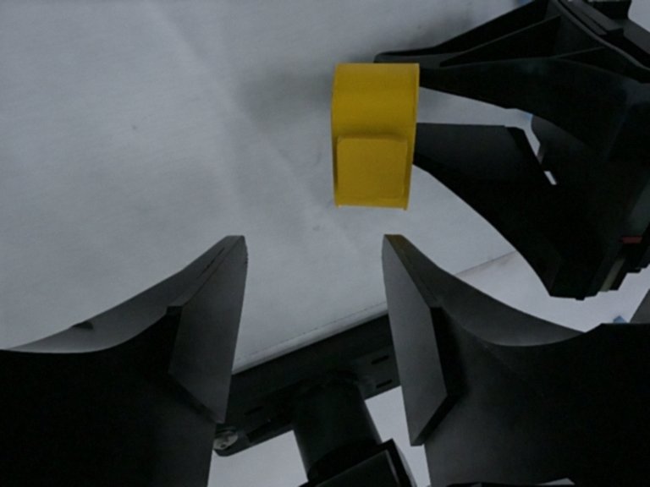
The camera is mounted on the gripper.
Query: What's the straight distance from the yellow rounded toy brick @ x=377, y=129 over to the spot at x=237, y=382 in inches? Number only.
Result: 10.4
Query: What's the straight distance from the spot at x=242, y=248 over to the spot at x=570, y=218 in inches? Number only.
Result: 5.1
Query: What's the straight distance from the spot at x=216, y=391 over to the spot at x=12, y=336 in inches? Number only.
Result: 8.6
Query: What's the straight distance from the spot at x=355, y=88 over to the spot at x=139, y=215 in inches? Number only.
Result: 5.6
Query: Tell me how much more distant the spot at x=237, y=382 is than the spot at x=242, y=248. Report lengths in inches. Number only.
Result: 8.4
